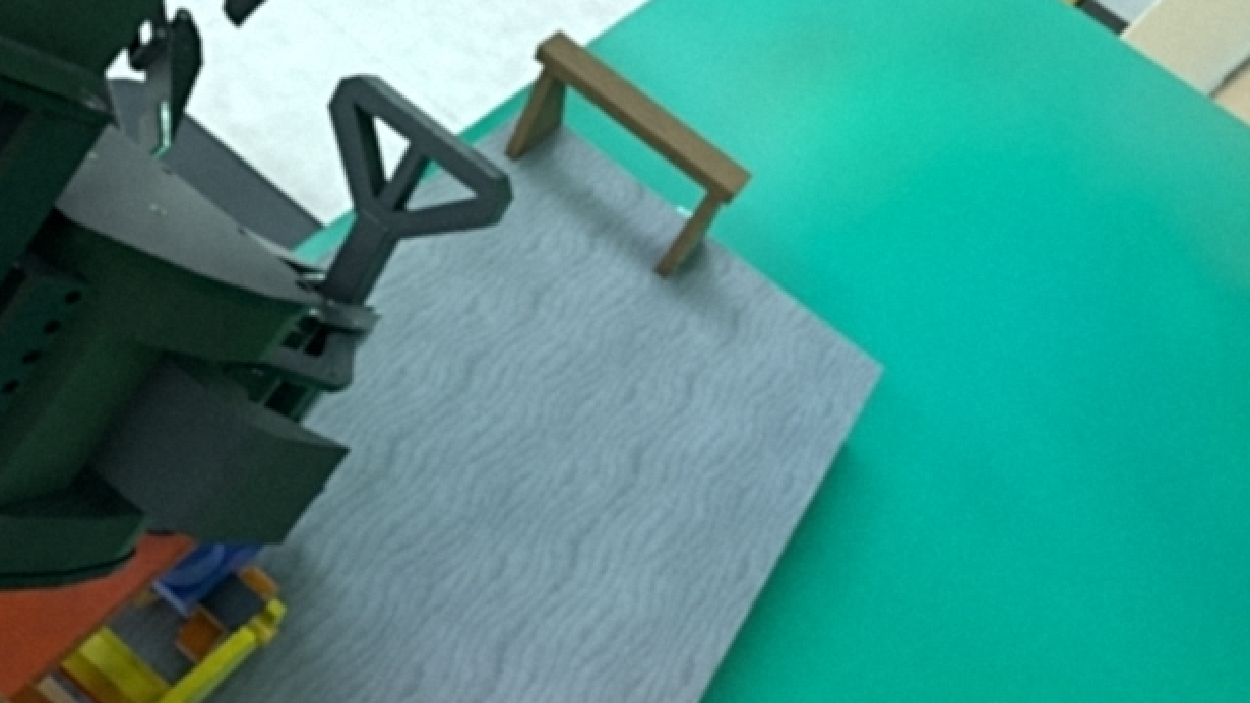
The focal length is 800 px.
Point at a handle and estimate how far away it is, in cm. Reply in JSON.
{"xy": [494, 194], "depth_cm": 23.9}
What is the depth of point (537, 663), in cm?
38.4
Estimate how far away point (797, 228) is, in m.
0.711
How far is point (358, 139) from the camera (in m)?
0.248
